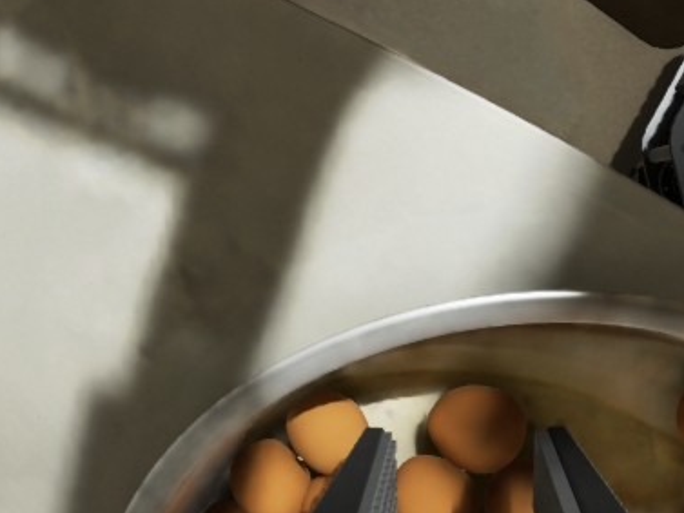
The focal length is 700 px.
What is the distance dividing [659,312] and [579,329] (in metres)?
0.051

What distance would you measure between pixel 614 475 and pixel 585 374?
3.7cm

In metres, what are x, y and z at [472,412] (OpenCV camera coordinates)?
(0.036, 0.044, 0.192)

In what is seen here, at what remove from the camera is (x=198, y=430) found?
17.5 centimetres

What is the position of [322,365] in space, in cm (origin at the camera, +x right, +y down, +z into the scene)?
(-0.5, 2.6, 17.0)

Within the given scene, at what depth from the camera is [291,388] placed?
0.172 metres

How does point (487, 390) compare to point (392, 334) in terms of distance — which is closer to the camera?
point (392, 334)

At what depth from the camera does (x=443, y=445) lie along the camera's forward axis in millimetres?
196

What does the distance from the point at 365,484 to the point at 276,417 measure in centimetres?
9.8

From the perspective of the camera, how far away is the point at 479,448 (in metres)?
0.190

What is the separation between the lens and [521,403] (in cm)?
21.3

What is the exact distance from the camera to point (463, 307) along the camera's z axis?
162 mm

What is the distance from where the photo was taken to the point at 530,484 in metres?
0.191

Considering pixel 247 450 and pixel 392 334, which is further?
pixel 247 450

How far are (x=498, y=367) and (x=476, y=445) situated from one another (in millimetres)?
32

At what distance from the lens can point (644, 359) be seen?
8.07 inches

